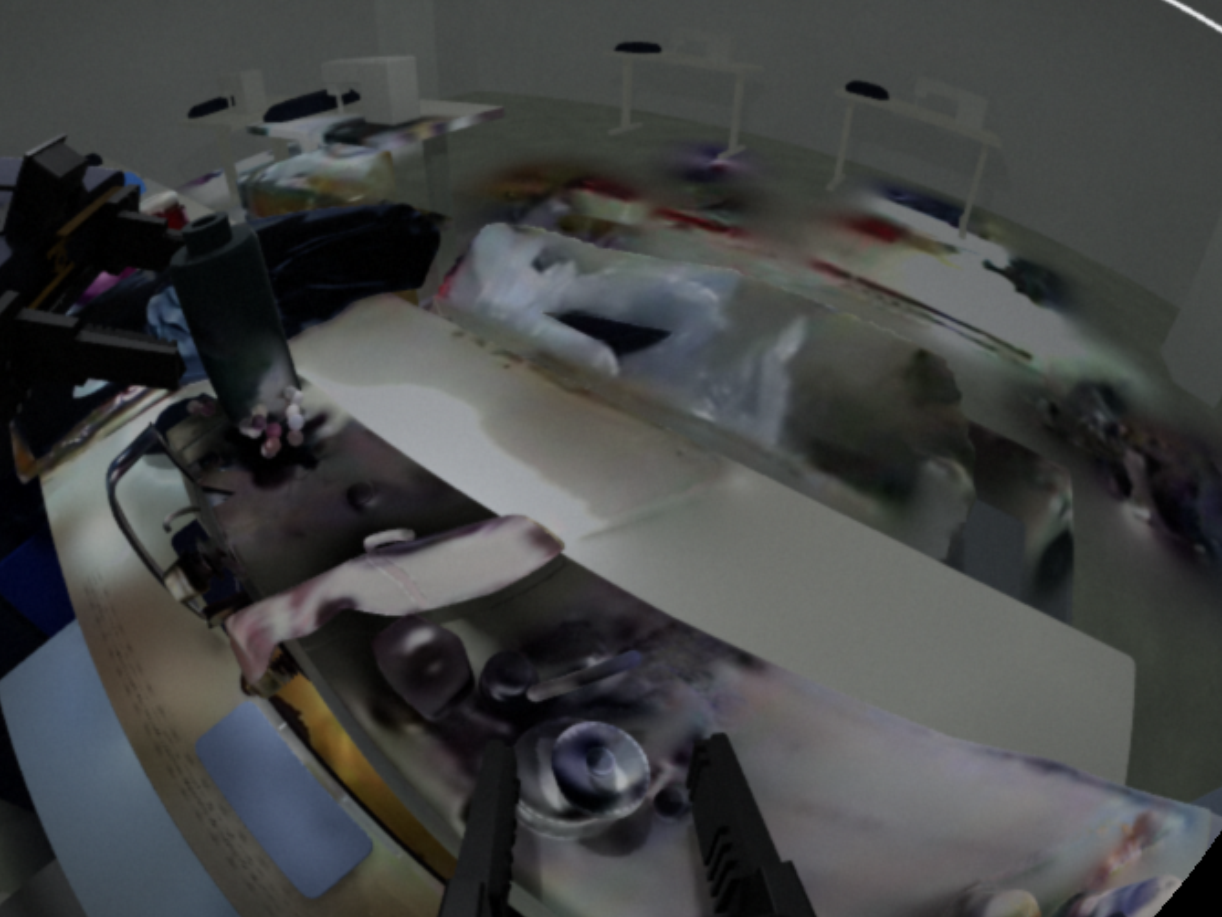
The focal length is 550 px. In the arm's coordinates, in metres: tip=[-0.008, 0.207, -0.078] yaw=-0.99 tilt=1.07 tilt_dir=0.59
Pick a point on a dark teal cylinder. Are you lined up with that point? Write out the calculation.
Dark teal cylinder: at (271, 388)
Going straight down, the gripper lands at: (602, 776)
Offset right in the image ≈ -0.122 m
Offset up in the image ≈ 0.121 m
Image right, in the arm's axes = (cos(yaw), sin(yaw)) = (cos(-0.99), sin(-0.99)) = (0.549, -0.836)
Image up, in the arm's axes = (-sin(yaw), cos(yaw)) = (0.836, 0.549)
Move = offset right × image right + offset up × image up = -0.122 × (0.549, -0.836) + 0.121 × (0.836, 0.549) = (0.034, 0.168) m
Goal = tip + move = (-0.008, 0.207) + (0.034, 0.168) = (0.026, 0.375) m
Length of the move = √(0.034² + 0.168²) = 0.171 m
Lined up (within 0.02 m)? 0.171 ≥ 0.02, so no
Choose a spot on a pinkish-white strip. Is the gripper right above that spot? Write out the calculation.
Pinkish-white strip: at (474, 559)
Going straight down, the gripper lands at: (602, 776)
Offset right in the image ≈ -0.037 m
Offset up in the image ≈ 0.064 m
Image right, in the arm's axes = (cos(yaw), sin(yaw)) = (cos(-0.99), sin(-0.99)) = (0.549, -0.836)
Image up, in the arm's axes = (-sin(yaw), cos(yaw)) = (0.836, 0.549)
Move = offset right × image right + offset up × image up = -0.037 × (0.549, -0.836) + 0.064 × (0.836, 0.549) = (0.033, 0.066) m
Goal = tip + move = (-0.008, 0.207) + (0.033, 0.066) = (0.025, 0.273) m
Length of the move = √(0.033² + 0.066²) = 0.074 m
Lined up (within 0.02 m)? 0.074 ≥ 0.02, so no
